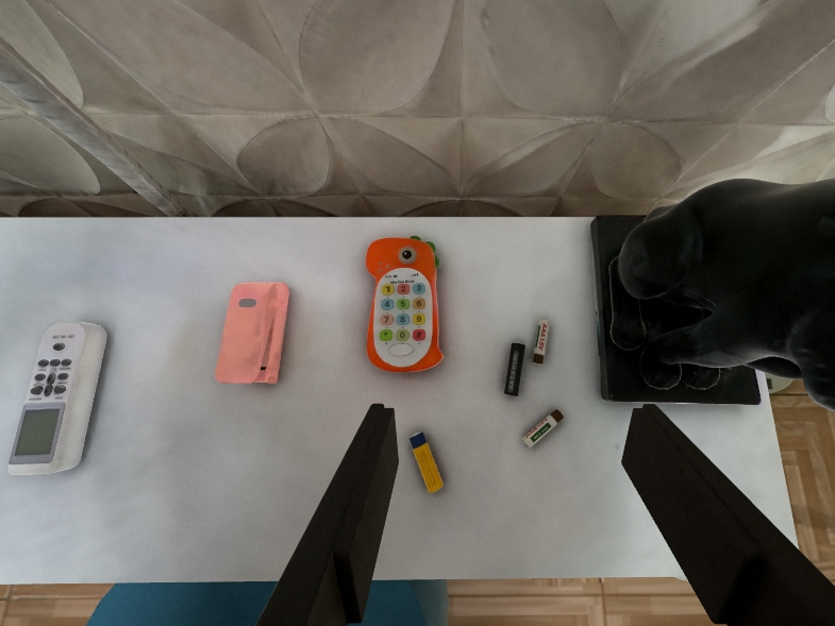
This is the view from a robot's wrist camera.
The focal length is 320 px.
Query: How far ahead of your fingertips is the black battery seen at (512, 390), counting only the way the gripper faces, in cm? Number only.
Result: 16.6
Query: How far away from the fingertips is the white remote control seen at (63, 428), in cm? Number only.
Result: 41.1
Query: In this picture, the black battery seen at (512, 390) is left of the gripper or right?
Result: right
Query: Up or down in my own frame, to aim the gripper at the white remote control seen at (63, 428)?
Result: down
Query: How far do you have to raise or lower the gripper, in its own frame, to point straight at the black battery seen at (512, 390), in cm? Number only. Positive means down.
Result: 10.3
